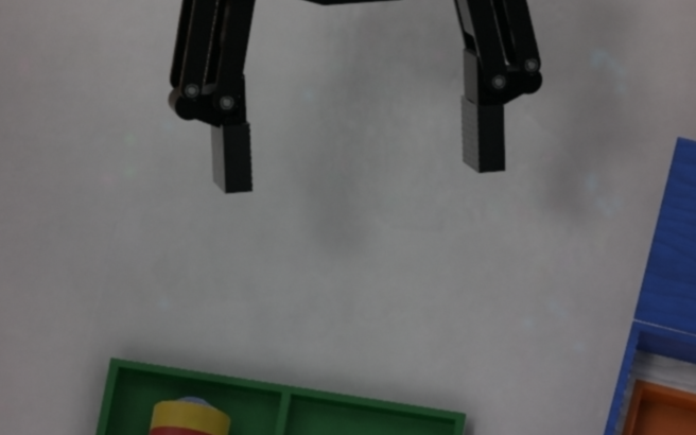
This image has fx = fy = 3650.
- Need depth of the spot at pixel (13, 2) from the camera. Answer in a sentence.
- The spot at pixel (13, 2) sits about 1.144 m away.
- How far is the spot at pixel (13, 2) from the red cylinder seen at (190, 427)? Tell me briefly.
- Roughly 0.159 m.
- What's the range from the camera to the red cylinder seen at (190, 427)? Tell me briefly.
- Depth: 1.071 m.
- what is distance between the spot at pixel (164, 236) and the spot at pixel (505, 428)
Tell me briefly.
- Roughly 0.120 m in a straight line.
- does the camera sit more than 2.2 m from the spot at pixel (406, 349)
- no
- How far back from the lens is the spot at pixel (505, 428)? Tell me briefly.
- 1.097 m or so.
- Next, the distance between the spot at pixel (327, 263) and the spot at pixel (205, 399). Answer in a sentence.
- I get 0.057 m.
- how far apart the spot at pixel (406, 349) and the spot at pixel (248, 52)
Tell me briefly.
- Around 0.108 m.
